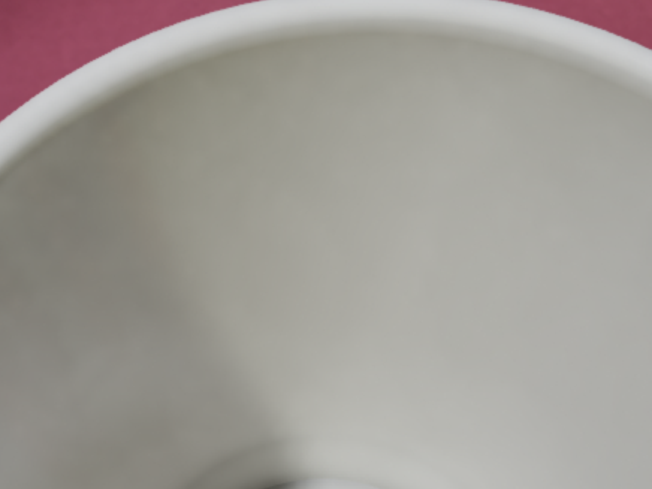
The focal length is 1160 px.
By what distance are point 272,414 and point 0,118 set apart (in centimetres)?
8.6

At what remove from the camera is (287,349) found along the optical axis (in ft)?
0.473

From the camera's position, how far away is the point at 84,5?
22.2 centimetres

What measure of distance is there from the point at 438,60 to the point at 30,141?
1.34 inches

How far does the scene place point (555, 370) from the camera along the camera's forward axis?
0.428 ft

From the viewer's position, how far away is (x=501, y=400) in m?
0.144

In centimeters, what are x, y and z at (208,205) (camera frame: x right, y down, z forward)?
(-1.1, -0.4, 11.1)

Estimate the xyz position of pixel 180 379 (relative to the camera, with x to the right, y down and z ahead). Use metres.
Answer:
(-0.017, 0.016, 0.138)

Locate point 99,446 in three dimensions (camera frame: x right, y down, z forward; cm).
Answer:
(-2.6, 2.3, 13.2)

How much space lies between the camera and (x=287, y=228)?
11.9 cm

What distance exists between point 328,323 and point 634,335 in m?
0.038

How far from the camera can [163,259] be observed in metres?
0.114

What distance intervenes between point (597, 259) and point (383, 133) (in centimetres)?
2.4

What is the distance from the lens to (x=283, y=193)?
11.3cm

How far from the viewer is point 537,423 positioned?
0.464 ft

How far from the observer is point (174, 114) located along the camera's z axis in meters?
0.096

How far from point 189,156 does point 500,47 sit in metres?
0.029

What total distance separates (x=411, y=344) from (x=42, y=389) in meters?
0.049
